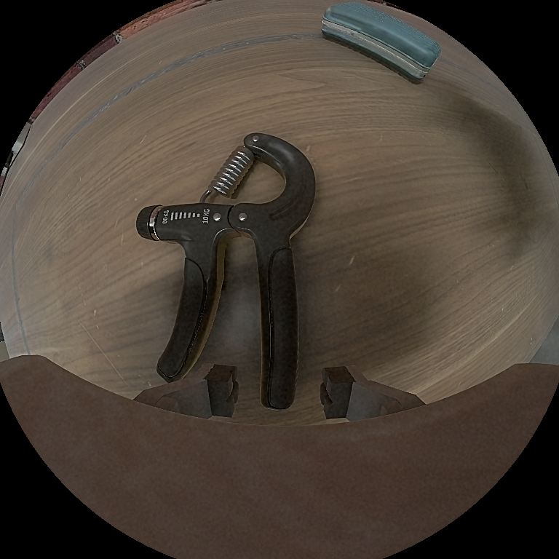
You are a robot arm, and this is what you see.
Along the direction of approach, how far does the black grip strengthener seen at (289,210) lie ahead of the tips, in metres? Approx. 0.014 m.
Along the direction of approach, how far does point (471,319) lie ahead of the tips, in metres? Approx. 0.032 m.
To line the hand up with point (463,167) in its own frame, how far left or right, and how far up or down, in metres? 0.164 m to the right, then 0.145 m up.
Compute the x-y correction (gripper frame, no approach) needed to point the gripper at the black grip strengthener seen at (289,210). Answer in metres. 0.005 m to the right, then 0.079 m up.
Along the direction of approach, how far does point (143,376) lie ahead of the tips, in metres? Approx. 0.033 m.
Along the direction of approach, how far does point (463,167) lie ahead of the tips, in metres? Approx. 0.031 m.
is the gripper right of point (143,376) Yes.
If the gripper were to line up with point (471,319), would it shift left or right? Right.
